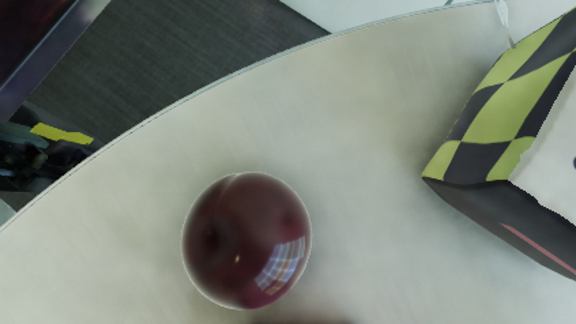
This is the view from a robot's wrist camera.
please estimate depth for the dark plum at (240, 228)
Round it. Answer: Somewhere near 11 cm.
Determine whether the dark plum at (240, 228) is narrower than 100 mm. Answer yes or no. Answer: Yes.
